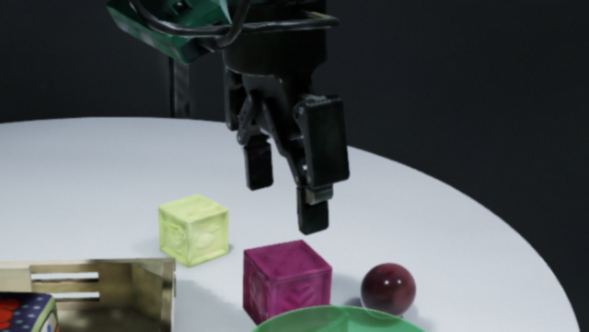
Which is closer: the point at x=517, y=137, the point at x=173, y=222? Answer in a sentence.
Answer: Of the point at x=517, y=137 and the point at x=173, y=222, the lower depth value goes to the point at x=173, y=222.
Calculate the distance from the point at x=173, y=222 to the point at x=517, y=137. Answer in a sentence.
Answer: As the crow flies, the point at x=173, y=222 to the point at x=517, y=137 is 102 centimeters.
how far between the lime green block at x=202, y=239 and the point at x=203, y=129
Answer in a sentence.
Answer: The distance from the lime green block at x=202, y=239 to the point at x=203, y=129 is 44 centimeters.
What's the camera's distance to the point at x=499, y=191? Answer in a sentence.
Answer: From the lens, the point at x=499, y=191 is about 169 centimeters away.
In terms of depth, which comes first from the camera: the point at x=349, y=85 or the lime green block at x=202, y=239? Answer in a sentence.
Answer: Between the point at x=349, y=85 and the lime green block at x=202, y=239, the one closer to the camera is the lime green block at x=202, y=239.
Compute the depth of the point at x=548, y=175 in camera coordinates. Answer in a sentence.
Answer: The estimated depth of the point at x=548, y=175 from the camera is 170 centimeters.
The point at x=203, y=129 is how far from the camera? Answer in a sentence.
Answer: In this image, the depth of the point at x=203, y=129 is roughly 125 centimeters.
